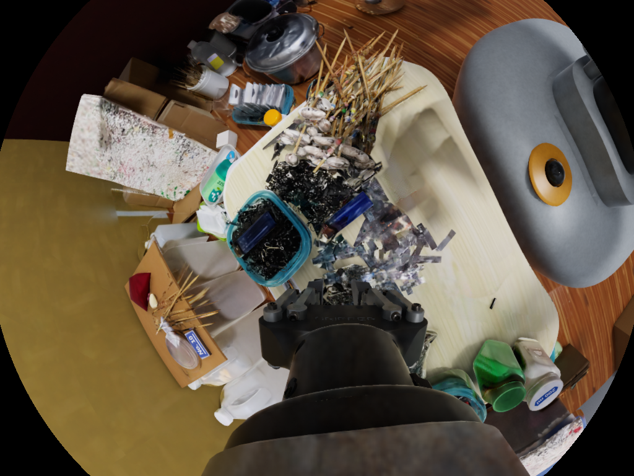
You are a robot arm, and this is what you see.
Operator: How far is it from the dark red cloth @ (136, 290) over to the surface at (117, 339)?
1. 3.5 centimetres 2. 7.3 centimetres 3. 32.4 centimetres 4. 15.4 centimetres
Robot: 4. 15.4 centimetres
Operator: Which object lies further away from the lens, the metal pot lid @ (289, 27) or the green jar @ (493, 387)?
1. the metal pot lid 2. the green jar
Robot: 1. the metal pot lid
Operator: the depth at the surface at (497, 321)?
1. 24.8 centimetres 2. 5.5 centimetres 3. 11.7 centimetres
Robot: 1. 24.8 centimetres
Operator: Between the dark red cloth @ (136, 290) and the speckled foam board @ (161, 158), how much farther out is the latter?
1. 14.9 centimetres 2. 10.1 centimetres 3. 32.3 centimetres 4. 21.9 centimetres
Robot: 1. 14.9 centimetres
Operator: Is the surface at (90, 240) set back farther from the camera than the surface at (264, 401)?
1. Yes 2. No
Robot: 1. Yes
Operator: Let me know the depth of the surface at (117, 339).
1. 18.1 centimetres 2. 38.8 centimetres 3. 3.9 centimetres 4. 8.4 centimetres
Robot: 2. 38.8 centimetres
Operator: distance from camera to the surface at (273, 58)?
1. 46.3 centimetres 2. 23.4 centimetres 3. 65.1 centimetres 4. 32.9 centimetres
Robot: 1. 46.3 centimetres
